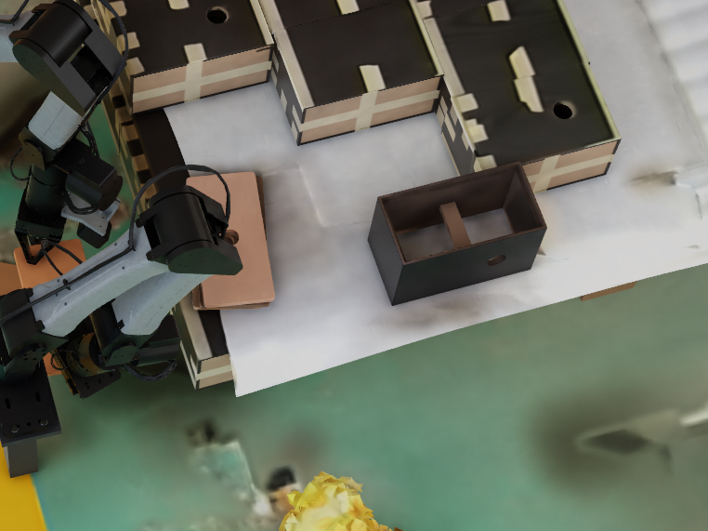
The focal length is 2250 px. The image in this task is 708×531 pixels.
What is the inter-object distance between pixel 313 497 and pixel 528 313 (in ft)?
1.652

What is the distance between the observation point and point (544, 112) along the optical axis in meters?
3.235

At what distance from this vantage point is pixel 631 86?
3402 millimetres

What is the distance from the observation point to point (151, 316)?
9.586 feet

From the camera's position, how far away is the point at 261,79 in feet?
10.909

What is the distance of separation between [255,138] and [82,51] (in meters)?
0.454

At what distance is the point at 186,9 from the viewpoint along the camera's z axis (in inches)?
127.90

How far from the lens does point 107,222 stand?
3222mm

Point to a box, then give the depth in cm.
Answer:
(549, 144), 321.2 cm

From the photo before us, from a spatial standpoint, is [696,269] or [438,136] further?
[696,269]

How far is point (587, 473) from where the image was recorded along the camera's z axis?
3.391 meters

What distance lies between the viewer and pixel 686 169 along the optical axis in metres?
3.348

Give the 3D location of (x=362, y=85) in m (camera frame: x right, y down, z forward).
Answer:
(0.013, -0.259, 3.224)

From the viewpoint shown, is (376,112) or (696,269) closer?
(376,112)

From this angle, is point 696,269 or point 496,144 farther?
point 696,269

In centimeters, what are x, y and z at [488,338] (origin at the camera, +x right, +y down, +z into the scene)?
(20.8, 11.4, 347.4)

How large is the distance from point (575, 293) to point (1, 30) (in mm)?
909

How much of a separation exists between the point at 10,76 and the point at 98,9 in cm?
32.9
